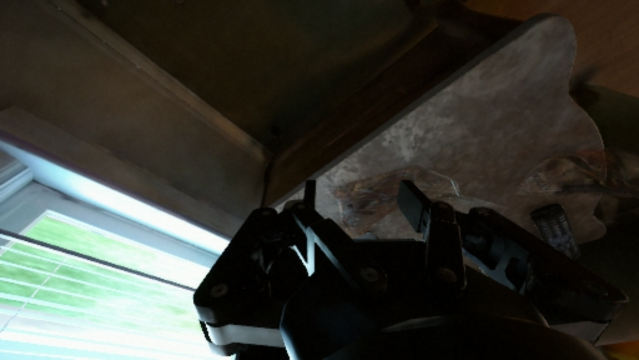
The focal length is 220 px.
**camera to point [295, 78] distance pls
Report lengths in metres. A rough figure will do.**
0.79 metres

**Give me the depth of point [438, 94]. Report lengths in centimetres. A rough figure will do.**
27 centimetres

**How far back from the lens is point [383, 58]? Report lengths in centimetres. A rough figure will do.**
74 centimetres

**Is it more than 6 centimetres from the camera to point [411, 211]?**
yes

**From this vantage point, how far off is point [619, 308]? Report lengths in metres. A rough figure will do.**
0.07 metres

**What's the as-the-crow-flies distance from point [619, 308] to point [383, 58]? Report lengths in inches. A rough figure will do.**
32 inches

